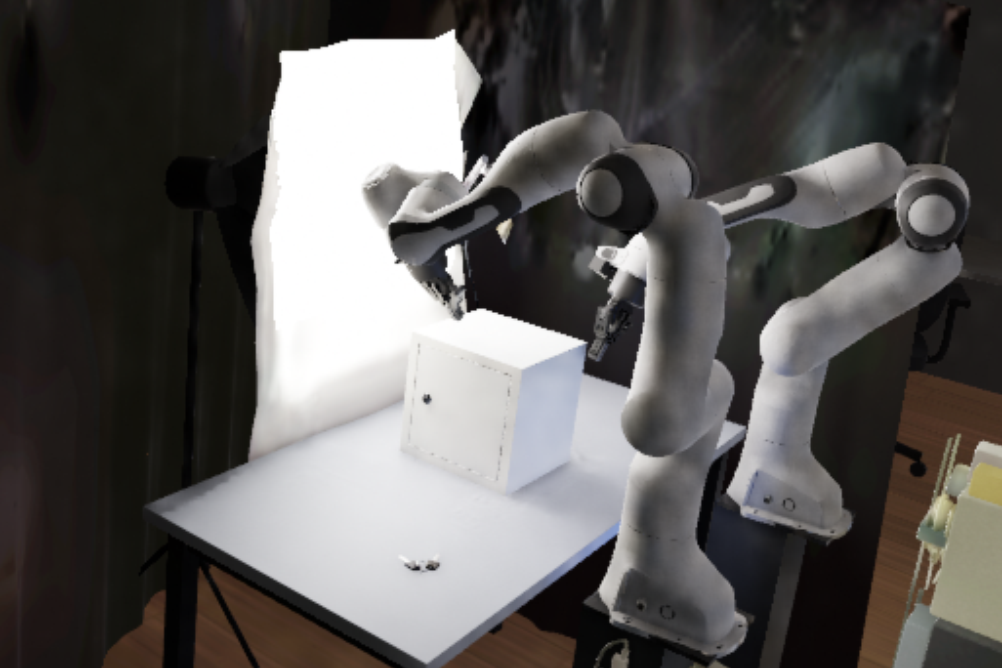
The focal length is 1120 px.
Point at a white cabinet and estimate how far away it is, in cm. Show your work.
Location: (497, 377)
Endpoints: (406, 389), (575, 414)
Size in pixels = √((575 - 406)² + (414 - 389)²) = 171 px
Real size ≈ 33.2 cm
Distance from the camera = focal length · real size / size in pixels = 1120 · 33.2 / 171 = 217.5 cm
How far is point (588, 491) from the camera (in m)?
2.084
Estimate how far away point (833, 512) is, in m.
2.009
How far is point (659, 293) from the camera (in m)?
1.570
